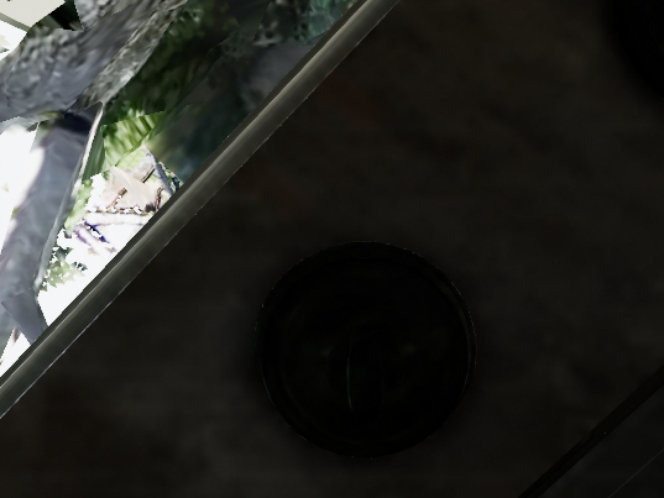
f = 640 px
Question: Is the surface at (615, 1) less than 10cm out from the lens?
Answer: No

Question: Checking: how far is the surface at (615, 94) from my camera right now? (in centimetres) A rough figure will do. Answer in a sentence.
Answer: The distance between the lens and the surface at (615, 94) is 18cm.

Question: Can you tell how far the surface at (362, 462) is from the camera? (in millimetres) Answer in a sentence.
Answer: The depth of the surface at (362, 462) is 187mm.

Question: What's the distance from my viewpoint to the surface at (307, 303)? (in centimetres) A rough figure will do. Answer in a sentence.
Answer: From the viewpoint of this photo, the surface at (307, 303) is 17cm away.

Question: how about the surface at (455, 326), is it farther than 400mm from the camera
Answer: No

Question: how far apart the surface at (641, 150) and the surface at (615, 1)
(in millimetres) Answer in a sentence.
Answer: Taking depth into account, the surface at (641, 150) and the surface at (615, 1) are 40mm apart.

